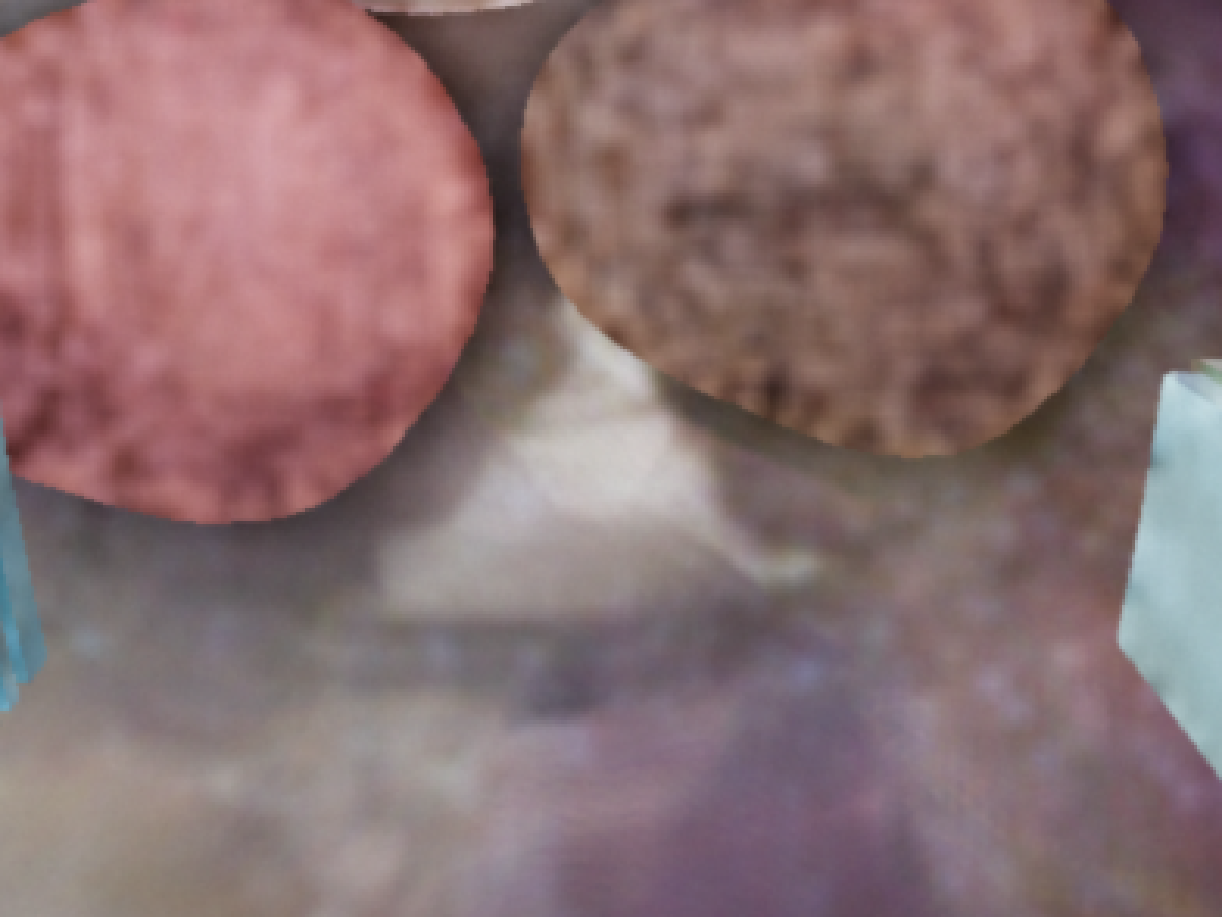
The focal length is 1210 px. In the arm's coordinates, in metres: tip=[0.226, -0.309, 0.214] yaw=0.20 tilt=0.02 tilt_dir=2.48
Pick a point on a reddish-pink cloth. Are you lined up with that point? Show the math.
Reddish-pink cloth: at (250, 282)
Going straight down, the gripper lands at: (578, 197)
Gap right in the image ≈ -0.068 m
Gap up in the image ≈ -0.016 m
Image right, in the arm's axes = (cos(yaw), sin(yaw)) = (cos(0.20), sin(0.20)) = (0.980, 0.199)
Image up, in the arm's axes = (-sin(yaw), cos(yaw)) = (-0.199, 0.980)
Move = gap right × image right + gap up × image up = -0.068 × (0.980, 0.199) + (-0.016) × (-0.199, 0.980) = (-0.063, -0.029) m
Goal = tip + move = (0.226, -0.309) + (-0.063, -0.029) = (0.163, -0.338) m
Distance to move = √((-0.063)² + (-0.029)²) = 0.069 m
Lined up (within 0.02 m)? 0.069 ≥ 0.02, so no
